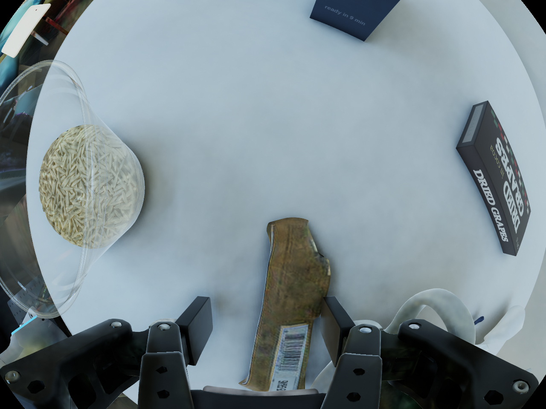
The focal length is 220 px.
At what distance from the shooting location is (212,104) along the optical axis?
11.3 centimetres

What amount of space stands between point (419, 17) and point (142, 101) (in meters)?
0.251

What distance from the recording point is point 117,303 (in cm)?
11.3

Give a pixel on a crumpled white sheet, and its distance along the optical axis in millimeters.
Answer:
(479,345), 142 millimeters

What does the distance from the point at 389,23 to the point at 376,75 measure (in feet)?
0.216

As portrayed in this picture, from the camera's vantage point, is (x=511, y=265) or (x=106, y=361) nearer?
(x=106, y=361)

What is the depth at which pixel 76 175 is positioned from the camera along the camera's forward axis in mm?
79

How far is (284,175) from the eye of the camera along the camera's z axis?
12.0 centimetres

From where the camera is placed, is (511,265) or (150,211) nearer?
(150,211)

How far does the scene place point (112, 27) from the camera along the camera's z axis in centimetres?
9.9

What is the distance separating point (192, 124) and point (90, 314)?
0.156m

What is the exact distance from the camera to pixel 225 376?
4.87 inches

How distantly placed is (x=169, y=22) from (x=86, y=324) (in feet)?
0.759

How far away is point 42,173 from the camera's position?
72 mm

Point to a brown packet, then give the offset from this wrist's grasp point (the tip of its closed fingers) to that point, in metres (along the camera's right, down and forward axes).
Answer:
(286, 276), offset (0.010, -0.026, -0.011)

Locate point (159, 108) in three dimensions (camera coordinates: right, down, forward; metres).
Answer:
(-0.067, -0.056, 0.110)

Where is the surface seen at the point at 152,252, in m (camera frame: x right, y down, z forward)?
(-0.070, 0.028, 0.114)

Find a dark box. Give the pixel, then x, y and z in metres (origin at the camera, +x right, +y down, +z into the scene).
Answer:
[480,148], at (0.160, -0.043, 0.114)

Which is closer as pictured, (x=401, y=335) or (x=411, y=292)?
(x=401, y=335)

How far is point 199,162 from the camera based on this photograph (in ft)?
0.376
